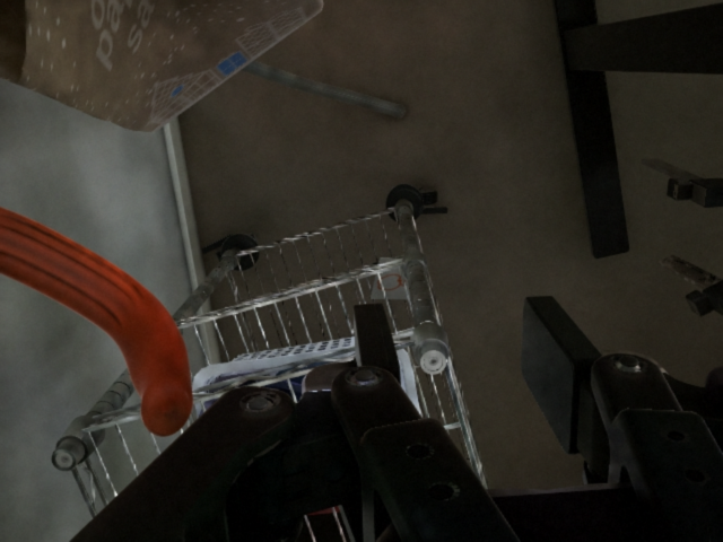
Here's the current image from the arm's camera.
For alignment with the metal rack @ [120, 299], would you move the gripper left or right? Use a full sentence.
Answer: To center on the metal rack @ [120, 299], the arm must translate left.
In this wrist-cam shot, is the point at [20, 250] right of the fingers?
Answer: no
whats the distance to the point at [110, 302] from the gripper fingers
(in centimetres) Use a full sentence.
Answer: The gap between the jaw tips and the point at [110, 302] is about 9.9 centimetres.
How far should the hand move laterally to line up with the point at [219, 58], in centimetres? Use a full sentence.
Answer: To line the gripper up with the point at [219, 58], it needs to move 10.5 centimetres to the left.
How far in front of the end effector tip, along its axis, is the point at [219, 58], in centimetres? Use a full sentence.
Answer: The approach depth from the fingertips to the point at [219, 58] is about 39.7 centimetres.
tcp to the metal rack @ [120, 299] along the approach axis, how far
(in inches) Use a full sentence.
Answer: The approach-axis offset between the TCP and the metal rack @ [120, 299] is 1.4 inches.
